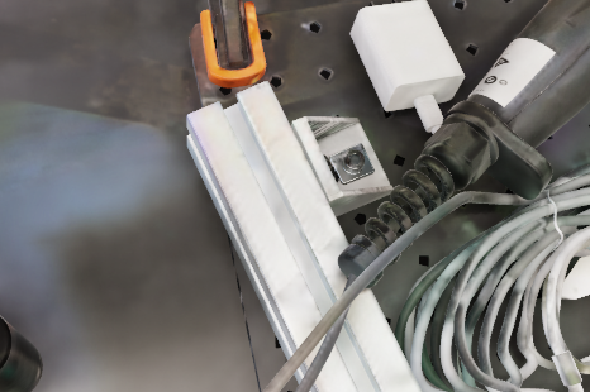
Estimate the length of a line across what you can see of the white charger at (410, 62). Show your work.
Real span ~ 4.0 cm
Endpoints: (372, 82), (448, 44)
Apparent span = sqrt((448 - 372)**2 + (82 - 44)**2) = 85 px
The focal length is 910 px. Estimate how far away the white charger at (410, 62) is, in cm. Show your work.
Depth = focal length * real span / apparent span = 910 * 4.0 / 85 = 42.8 cm
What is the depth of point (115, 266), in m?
0.431
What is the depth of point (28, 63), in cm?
45.3
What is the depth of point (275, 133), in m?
0.397
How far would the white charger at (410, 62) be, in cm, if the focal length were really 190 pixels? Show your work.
Depth = focal length * real span / apparent span = 190 * 4.0 / 85 = 8.9 cm
